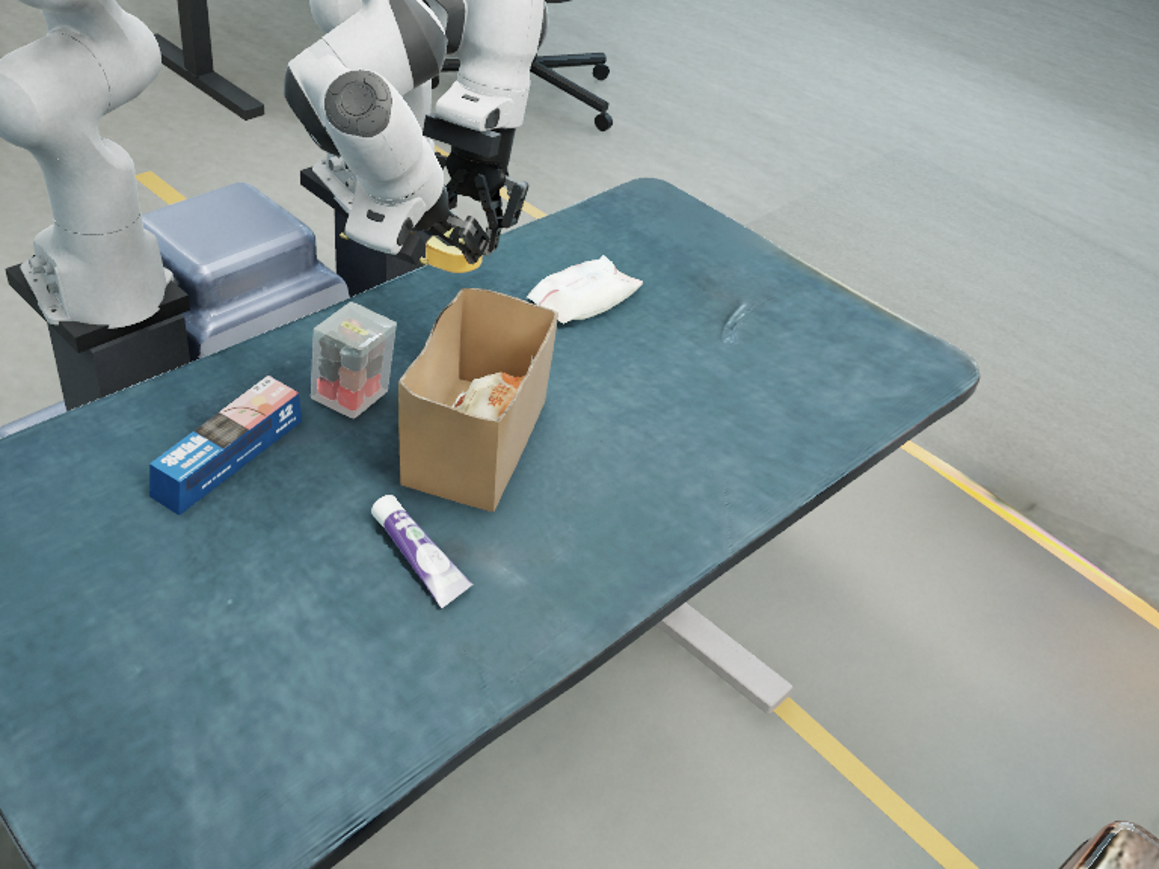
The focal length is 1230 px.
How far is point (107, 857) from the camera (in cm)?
113.3
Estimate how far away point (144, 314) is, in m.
1.703
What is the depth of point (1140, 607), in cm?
256.6
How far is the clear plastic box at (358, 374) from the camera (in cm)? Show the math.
True size ≈ 10.2 cm
Edge pixels: (310, 374), (388, 374)
Size in the image = 388 − 310 = 78 px
Distance = focal length × true size ÷ size in the image = 1230 × 10.2 ÷ 78 = 160.8 cm
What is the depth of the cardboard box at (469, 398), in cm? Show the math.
True size ≈ 28.2 cm
Edge pixels: (439, 496), (502, 294)
Size in the image = √((502 − 439)² + (496 − 294)²) = 212 px
Distance = focal length × true size ÷ size in the image = 1230 × 28.2 ÷ 212 = 163.6 cm
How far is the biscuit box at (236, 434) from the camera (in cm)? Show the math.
True size ≈ 22.5 cm
Edge pixels: (152, 498), (296, 390)
Size in the image = √((296 − 152)² + (498 − 390)²) = 180 px
Distance = focal length × true size ÷ size in the image = 1230 × 22.5 ÷ 180 = 153.8 cm
